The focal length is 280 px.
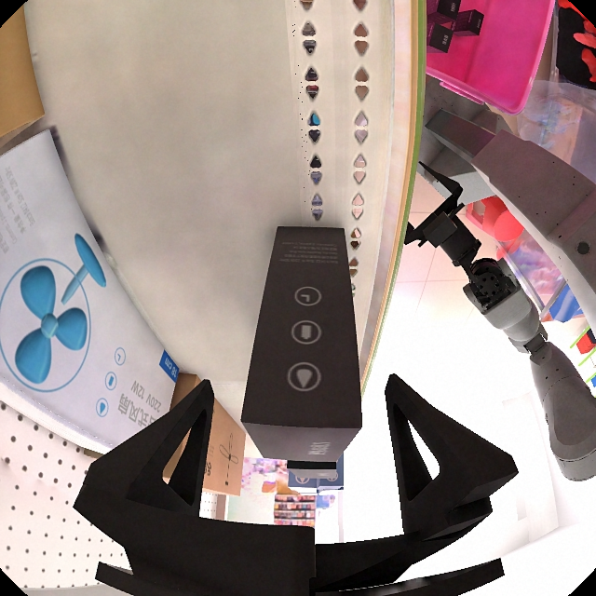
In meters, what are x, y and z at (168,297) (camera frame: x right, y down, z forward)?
(-0.113, 0.000, 0.223)

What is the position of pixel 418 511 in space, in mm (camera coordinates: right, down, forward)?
(48, 86, 80)

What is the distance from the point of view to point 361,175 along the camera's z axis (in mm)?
1405

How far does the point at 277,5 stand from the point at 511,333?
67.3 centimetres

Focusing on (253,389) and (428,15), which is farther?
(428,15)

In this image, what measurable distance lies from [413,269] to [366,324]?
184.2cm

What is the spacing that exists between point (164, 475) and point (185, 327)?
0.559 feet

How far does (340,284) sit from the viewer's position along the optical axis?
0.443ft

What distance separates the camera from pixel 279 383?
9.9 centimetres

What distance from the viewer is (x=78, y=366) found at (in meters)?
0.15

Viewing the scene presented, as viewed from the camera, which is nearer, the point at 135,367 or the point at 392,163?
the point at 392,163

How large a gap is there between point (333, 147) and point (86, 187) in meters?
0.17

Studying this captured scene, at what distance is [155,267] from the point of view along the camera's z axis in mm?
198

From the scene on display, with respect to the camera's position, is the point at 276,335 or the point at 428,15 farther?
the point at 428,15

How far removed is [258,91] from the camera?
11.1 cm

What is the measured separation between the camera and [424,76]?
4.26 inches

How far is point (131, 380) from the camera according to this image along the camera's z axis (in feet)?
0.72

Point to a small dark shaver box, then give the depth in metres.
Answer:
[295,407], 0.093 metres
